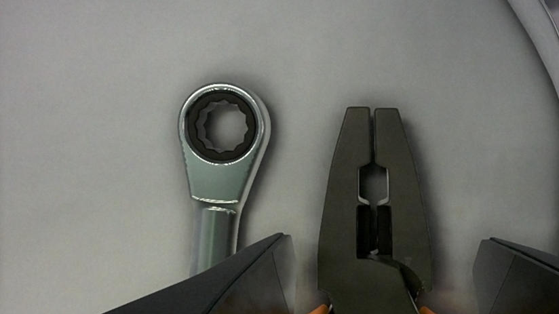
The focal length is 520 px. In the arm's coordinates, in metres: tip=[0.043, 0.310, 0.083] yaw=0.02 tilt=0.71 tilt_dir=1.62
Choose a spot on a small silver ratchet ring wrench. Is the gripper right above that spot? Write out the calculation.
Small silver ratchet ring wrench: at (230, 186)
Spot straight below the gripper: (380, 226)
Error right in the image: about -0.034 m
Error up in the image: about 0.009 m
Image right, in the arm's axes = (cos(yaw), sin(yaw)) = (cos(0.02), sin(0.02)) = (1.000, 0.020)
Image up, in the arm's axes = (-sin(yaw), cos(yaw)) = (-0.020, 1.000)
Move = error right * image right + error up * image up = -0.034 * (1.000, 0.020) + 0.009 * (-0.020, 1.000) = (-0.034, 0.008) m
New position = tip + move = (0.043, 0.310) + (-0.034, 0.008) = (0.009, 0.318) m
Length of the move = sqrt((-0.034)^2 + 0.008^2) = 0.035 m
Lined up (within 0.02 m)? 0.035 >= 0.02, so no
